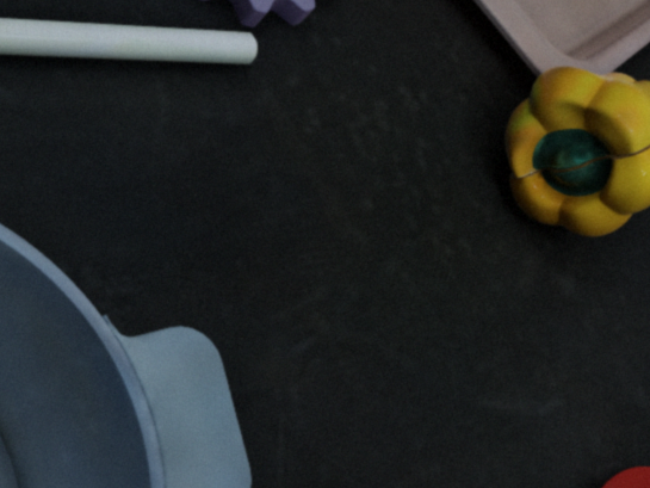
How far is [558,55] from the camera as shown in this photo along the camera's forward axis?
0.364 m

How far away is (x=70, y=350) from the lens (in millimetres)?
224

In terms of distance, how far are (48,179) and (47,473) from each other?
0.075 metres

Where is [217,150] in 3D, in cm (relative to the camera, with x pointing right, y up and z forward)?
(-2.9, 2.5, 30.6)

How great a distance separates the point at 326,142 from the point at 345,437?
8.5cm

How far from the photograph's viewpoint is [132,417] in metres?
0.214

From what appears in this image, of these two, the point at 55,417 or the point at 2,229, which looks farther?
the point at 55,417

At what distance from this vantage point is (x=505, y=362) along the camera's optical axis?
330mm

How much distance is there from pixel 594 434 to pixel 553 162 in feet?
0.273

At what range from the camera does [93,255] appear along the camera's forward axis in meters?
0.279

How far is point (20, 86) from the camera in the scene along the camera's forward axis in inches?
11.19

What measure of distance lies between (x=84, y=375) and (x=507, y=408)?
5.64 inches

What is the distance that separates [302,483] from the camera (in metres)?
0.286

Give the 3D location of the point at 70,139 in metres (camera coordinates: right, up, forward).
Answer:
(-0.063, 0.026, 0.286)

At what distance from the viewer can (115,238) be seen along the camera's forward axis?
283 millimetres

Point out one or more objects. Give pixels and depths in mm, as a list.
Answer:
- white rod (200, 44): 303 mm
